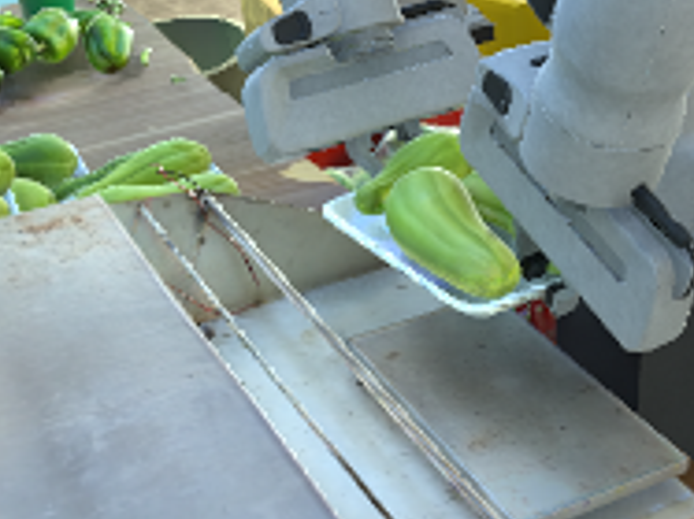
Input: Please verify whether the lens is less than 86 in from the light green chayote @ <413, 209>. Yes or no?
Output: Yes.
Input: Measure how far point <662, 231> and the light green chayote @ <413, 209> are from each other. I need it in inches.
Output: 8.2 in.
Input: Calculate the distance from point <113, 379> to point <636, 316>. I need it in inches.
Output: 12.7 in.
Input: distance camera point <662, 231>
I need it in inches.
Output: 30.7 in.
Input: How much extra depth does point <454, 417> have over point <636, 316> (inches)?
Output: 8.0 in.
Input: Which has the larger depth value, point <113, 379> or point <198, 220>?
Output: Point <198, 220>.
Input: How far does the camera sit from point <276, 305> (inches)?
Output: 47.7 in.
